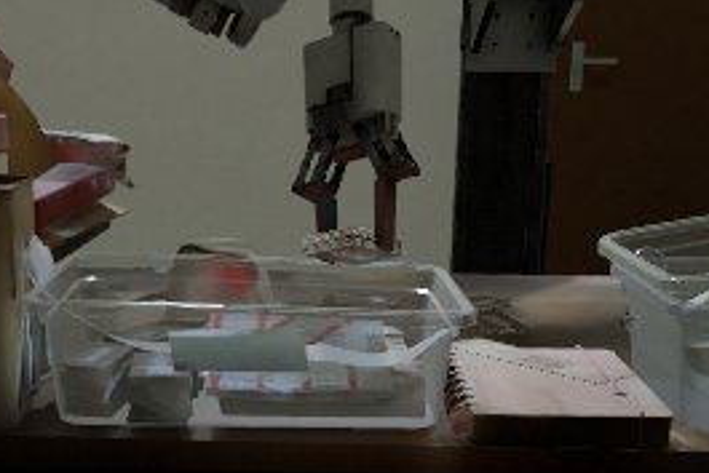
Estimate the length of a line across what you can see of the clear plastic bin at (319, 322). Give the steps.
Actual span ≈ 32.1 cm
Edge pixels: (48, 337), (452, 344)
Apparent span = √((452 − 48)² + (344 − 337)²) = 404 px
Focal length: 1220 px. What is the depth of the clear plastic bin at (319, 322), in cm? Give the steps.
Distance from the camera = focal length × actual span ÷ apparent span = 1220 × 32.1 ÷ 404 = 96.9 cm
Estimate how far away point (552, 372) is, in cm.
107.6
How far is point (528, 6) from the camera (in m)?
1.86
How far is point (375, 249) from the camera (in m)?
1.04
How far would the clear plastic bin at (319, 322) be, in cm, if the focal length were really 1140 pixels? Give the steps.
Distance from the camera = focal length × actual span ÷ apparent span = 1140 × 32.1 ÷ 404 = 90.6 cm
